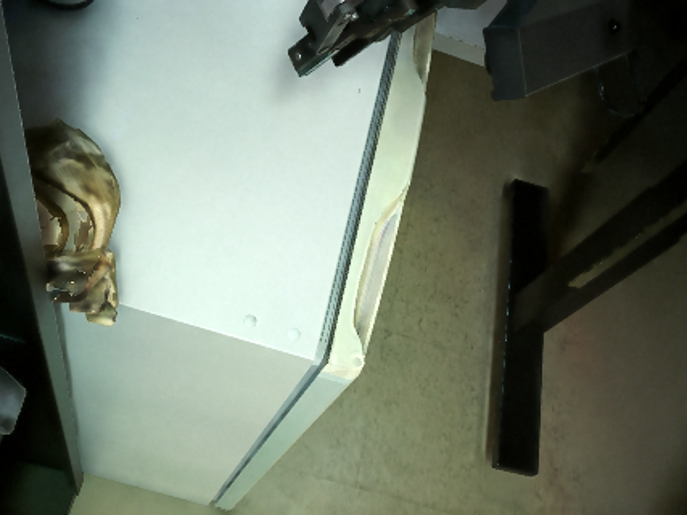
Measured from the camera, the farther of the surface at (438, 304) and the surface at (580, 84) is the surface at (580, 84).
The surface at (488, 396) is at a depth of 5 feet.
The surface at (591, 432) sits 5 feet from the camera.
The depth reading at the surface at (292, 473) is 5 feet.
